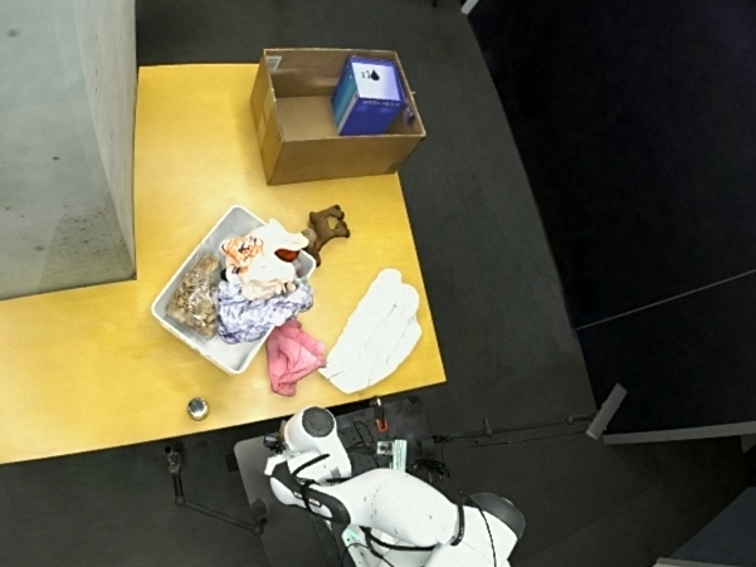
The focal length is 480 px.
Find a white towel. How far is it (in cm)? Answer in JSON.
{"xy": [379, 327], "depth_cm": 149.5}
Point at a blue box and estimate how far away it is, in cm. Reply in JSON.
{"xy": [375, 108], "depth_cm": 146.3}
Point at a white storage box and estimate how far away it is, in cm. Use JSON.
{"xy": [227, 360], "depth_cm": 127.4}
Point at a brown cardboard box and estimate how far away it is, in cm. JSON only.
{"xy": [286, 86], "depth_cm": 146.7}
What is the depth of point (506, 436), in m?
2.50
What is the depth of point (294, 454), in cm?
103.6
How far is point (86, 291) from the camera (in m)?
1.12
